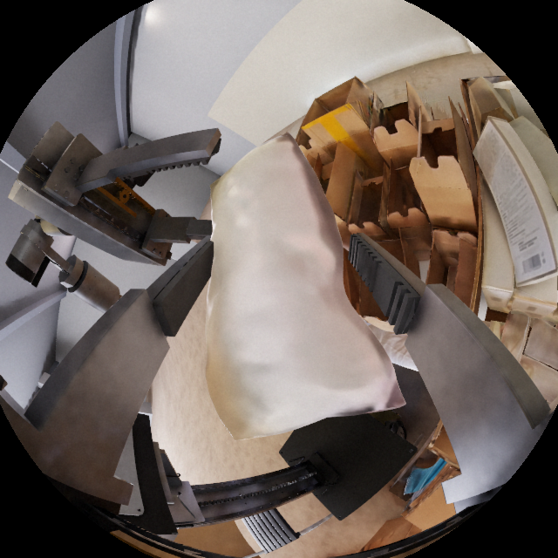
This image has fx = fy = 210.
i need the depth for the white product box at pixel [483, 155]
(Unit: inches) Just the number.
6.1
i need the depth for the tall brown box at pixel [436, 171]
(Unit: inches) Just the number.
7.8
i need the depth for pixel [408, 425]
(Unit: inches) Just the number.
27.9
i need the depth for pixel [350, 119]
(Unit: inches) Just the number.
15.9
